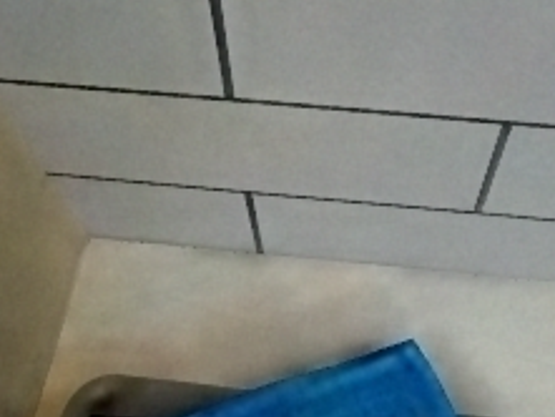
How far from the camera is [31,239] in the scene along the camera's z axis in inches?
7.43

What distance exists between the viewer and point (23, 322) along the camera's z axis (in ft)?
0.628

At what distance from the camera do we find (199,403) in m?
0.200

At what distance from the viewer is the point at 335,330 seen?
0.211 m

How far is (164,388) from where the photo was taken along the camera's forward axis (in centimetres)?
20.2

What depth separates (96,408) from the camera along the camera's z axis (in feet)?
0.659

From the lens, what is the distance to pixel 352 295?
0.703 feet

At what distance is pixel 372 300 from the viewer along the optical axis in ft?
0.700

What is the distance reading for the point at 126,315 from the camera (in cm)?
21.5
